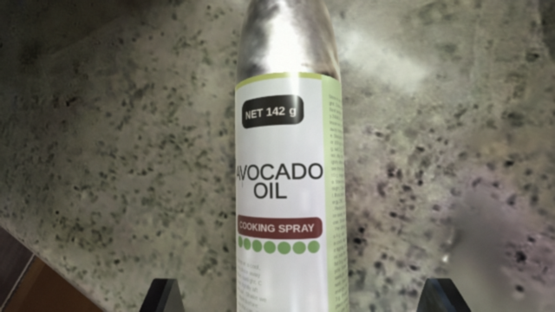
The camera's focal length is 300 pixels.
I need to point straight at pixel 26,98. How much left/right, how much up/down? Answer: Left 18.2 centimeters / up 3.5 centimeters
Give me the side offset to the bottle @ 274,138, measured from the fingertips. Answer: Left 1.0 centimeters
To line the hand up with pixel 70,140, how far left or right, and how far up or down? Answer: Left 14.6 centimeters / up 1.2 centimeters
Left or right of the claw is pixel 48,94? Answer: Left
Along the approach direction, how far is the bottle @ 274,138 past the fingertips? Answer: 2.7 centimeters
